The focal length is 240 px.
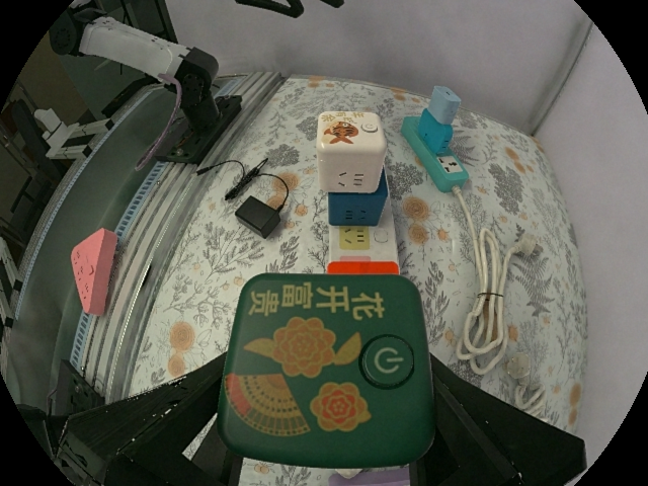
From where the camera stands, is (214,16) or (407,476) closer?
(407,476)

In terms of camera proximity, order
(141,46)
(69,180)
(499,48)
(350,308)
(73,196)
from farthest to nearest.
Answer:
(69,180) → (73,196) → (499,48) → (141,46) → (350,308)

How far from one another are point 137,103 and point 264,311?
0.92 m

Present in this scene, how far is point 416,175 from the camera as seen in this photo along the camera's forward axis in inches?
13.82

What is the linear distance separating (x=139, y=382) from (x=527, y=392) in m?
0.53

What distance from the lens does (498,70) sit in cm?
34.7

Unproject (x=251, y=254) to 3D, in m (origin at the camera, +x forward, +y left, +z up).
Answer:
(0.297, 0.092, -0.015)

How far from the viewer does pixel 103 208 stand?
342 millimetres

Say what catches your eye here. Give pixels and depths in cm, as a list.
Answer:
- white cube plug adapter (338, 154): 17.8 cm
- pink triangular power strip (93, 264): 24.3 cm
- dark green plug adapter (302, 351): 5.7 cm
- teal power strip (446, 176): 31.1 cm
- black power adapter (259, 212): 29.3 cm
- dark blue plug adapter (354, 212): 24.9 cm

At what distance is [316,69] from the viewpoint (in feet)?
1.64

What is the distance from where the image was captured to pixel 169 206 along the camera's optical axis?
0.33 metres

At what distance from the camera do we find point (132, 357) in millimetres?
246

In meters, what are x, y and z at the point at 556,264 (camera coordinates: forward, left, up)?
(0.276, -0.402, -0.038)

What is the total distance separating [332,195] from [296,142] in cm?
21.4

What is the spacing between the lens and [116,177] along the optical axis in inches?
14.85

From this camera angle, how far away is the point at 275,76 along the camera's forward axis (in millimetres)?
512

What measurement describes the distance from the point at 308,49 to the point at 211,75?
0.30 m

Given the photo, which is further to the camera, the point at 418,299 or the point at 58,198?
the point at 58,198
